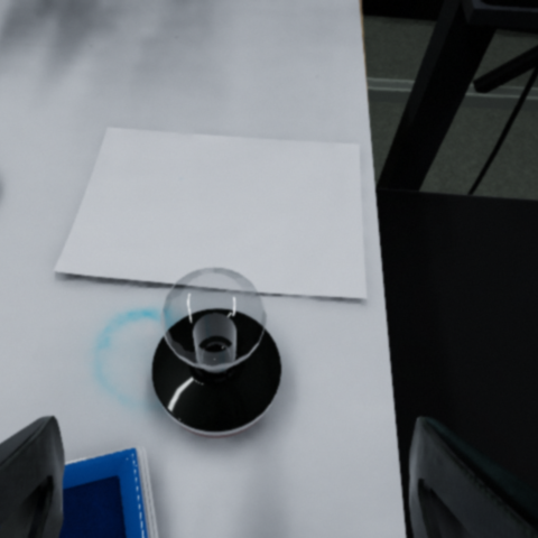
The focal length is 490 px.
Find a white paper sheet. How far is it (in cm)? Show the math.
Position in the image: (250, 204)
Edges: (81, 203), (362, 222)
Apparent size = √((362 - 81)² + (222 - 203)²) = 282 px
True size ≈ 14.7 cm
Distance from the camera = focal length · true size / apparent size = 490 · 14.7 / 282 = 25.5 cm
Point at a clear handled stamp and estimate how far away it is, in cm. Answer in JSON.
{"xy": [207, 321], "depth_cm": 14.7}
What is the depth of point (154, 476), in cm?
18.9
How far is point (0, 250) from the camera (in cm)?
24.5
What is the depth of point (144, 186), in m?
0.266
